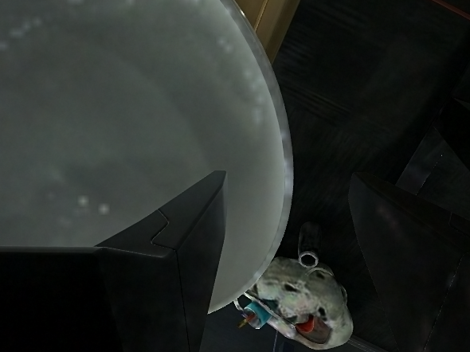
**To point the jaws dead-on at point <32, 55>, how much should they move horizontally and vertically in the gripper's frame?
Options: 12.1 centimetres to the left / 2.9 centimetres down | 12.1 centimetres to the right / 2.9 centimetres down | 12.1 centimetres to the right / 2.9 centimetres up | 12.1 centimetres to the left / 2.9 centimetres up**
12.1 centimetres to the left / 2.9 centimetres up

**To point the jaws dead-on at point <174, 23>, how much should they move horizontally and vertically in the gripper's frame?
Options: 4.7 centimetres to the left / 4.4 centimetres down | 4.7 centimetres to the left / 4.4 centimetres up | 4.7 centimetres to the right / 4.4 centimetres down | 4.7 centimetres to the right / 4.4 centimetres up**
4.7 centimetres to the left / 4.4 centimetres up

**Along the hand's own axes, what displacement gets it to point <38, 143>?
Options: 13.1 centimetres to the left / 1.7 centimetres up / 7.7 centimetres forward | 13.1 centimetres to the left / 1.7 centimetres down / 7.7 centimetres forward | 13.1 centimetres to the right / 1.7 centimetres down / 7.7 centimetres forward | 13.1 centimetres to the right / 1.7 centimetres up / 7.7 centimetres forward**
13.1 centimetres to the left / 1.7 centimetres down / 7.7 centimetres forward

